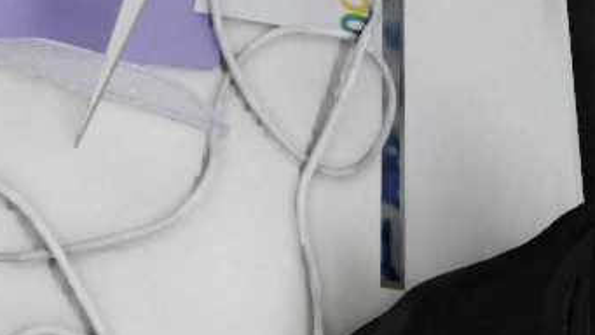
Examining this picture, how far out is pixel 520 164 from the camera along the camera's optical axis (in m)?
1.019

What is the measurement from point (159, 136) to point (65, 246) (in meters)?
0.125

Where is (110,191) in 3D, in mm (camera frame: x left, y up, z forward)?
(139, -18, 909)

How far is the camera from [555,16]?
1095 millimetres

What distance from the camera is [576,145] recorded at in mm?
1045

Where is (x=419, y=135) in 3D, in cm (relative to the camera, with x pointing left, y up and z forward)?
(-9.9, 2.7, 100.4)

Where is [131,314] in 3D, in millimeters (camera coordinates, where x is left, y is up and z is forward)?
(118, -105, 875)

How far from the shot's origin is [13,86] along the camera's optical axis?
922 mm

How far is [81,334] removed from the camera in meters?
0.848

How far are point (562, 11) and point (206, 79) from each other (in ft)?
1.122

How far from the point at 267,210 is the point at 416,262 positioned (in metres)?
0.121

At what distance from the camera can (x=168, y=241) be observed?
905mm

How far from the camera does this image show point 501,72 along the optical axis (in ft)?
3.454

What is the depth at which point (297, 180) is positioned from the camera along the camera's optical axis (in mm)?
956

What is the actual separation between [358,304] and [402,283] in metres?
0.041

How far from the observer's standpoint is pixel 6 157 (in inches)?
35.31

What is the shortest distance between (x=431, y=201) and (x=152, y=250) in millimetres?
230

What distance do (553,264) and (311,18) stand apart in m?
0.342
